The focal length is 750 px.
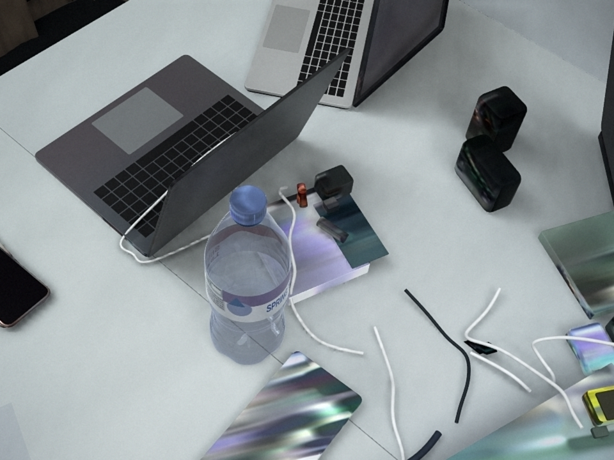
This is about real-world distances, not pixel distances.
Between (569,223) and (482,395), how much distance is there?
12.57 inches

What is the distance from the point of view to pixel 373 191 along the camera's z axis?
116.9 centimetres

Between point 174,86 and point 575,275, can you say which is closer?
point 575,275

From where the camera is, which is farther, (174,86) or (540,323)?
(174,86)

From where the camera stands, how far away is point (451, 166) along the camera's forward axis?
1.210 meters

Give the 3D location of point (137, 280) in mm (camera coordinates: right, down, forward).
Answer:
(-236, 71, 1051)

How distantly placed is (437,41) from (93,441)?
91.0 cm

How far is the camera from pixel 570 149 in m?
1.249

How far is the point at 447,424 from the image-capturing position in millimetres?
961

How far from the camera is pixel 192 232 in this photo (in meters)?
1.103

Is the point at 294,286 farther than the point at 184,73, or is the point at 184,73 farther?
the point at 184,73

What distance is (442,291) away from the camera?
107.4 centimetres

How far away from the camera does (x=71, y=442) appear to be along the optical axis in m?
0.917

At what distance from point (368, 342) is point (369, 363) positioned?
0.031m

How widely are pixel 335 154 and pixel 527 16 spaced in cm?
53.0

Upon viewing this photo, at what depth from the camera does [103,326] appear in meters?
1.007

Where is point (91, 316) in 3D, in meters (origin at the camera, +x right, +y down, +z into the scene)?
(-0.290, 0.116, 1.015)
